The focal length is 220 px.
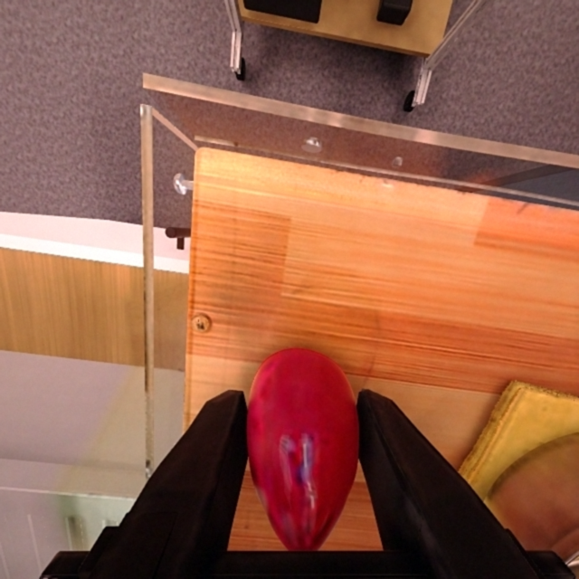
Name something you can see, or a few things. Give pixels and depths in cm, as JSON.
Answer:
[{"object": "red toy", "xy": [311, 482], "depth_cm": 5.4}, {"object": "yellow rag", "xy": [536, 406], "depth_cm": 9.1}]

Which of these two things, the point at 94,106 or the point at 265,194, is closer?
the point at 265,194

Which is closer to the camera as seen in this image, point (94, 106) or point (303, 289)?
point (303, 289)

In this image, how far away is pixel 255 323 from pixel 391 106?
0.763 metres

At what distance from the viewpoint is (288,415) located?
61 millimetres

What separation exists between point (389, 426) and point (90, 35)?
0.970 meters

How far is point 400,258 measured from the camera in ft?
0.274

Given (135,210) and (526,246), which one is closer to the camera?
(526,246)

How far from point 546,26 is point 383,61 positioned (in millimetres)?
412

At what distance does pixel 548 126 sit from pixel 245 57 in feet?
2.750

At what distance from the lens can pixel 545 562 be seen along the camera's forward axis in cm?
4.3

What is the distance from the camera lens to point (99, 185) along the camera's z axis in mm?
621

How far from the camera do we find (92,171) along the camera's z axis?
2.010 feet

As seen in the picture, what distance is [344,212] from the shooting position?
0.079 metres

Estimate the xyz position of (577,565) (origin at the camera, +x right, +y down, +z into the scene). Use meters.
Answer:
(0.149, 0.143, 0.113)

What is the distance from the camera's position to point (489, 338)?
92 mm

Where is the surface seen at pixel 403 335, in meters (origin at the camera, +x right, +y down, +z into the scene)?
(0.048, 0.019, 0.091)

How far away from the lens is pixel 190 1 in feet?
1.723
